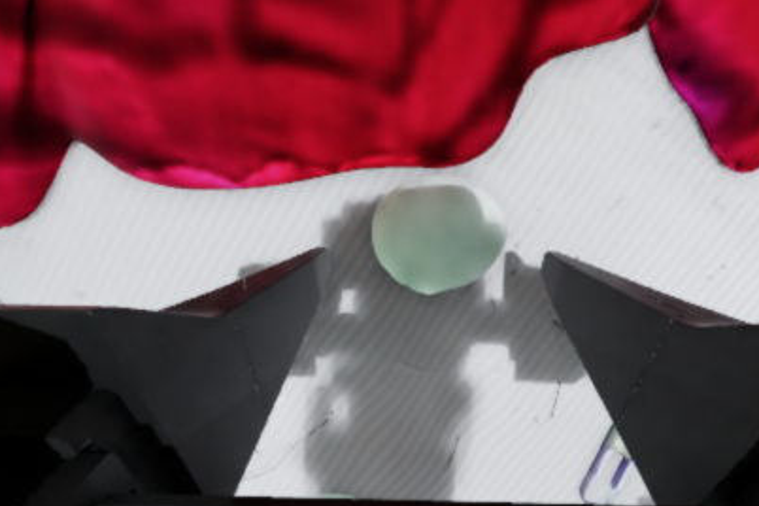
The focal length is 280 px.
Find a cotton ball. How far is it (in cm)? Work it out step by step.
Position in the image: (412, 225)
Endpoints: (392, 277), (481, 188)
Span in the image = sqrt((481 - 392)^2 + (277 - 188)^2) = 126 px
True span ≈ 5.5 cm
Depth = focal length * true span / span in the image = 280 * 5.5 / 126 = 12.2 cm
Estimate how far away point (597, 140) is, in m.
0.145
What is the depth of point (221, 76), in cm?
12.0
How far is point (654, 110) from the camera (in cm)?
14.3
